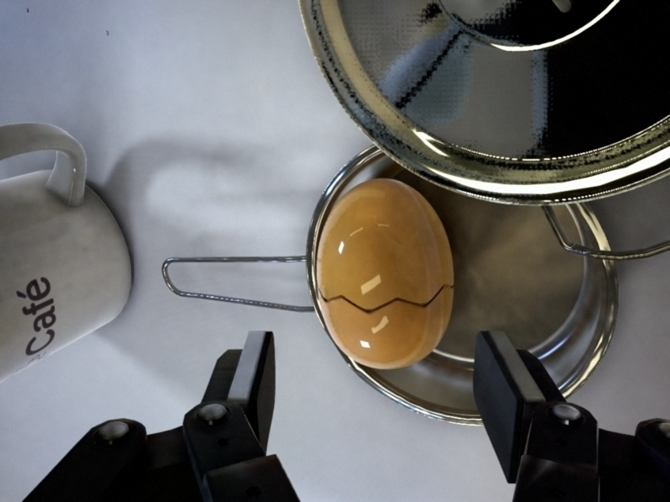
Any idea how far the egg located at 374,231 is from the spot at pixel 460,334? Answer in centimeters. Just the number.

6.7

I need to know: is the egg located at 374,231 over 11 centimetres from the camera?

yes

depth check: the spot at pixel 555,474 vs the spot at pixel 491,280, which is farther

spot at pixel 491,280

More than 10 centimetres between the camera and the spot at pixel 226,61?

yes

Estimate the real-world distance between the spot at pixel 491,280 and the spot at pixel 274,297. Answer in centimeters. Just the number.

9.3

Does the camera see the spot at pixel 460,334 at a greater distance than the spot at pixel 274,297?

no

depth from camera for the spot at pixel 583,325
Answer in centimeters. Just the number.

19.6

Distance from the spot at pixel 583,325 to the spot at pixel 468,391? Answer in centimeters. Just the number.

4.5

